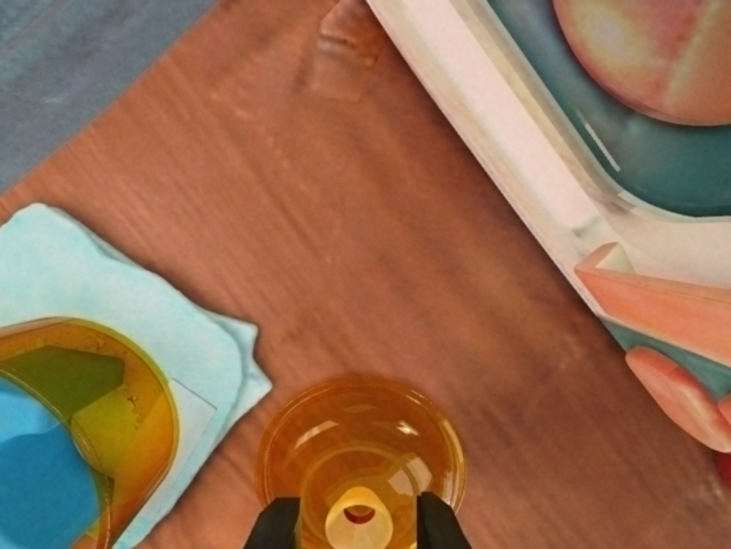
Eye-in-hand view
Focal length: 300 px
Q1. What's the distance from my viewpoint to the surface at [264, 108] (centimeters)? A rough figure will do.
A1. 11 centimeters.

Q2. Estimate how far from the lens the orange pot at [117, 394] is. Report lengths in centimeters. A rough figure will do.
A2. Somewhere near 9 centimeters.

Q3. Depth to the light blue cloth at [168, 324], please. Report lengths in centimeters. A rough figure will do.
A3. Close to 11 centimeters.

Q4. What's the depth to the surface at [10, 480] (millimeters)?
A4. It's about 97 millimeters away.

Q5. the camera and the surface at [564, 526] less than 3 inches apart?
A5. no

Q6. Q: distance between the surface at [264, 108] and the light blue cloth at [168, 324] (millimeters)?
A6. Around 87 millimeters.

